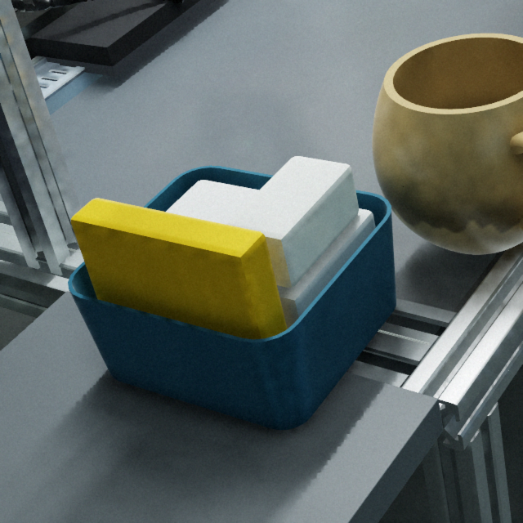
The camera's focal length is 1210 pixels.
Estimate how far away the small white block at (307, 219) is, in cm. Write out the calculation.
True size ≈ 4.1 cm
Opposite edges: (268, 180), (331, 243)
Size in the image = √((331 - 268)² + (243 - 180)²) = 89 px
Depth = focal length × true size / size in the image = 1210 × 4.1 / 89 = 55.7 cm
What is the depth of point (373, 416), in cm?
54.1
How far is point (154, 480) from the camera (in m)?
0.536
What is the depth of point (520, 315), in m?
0.582
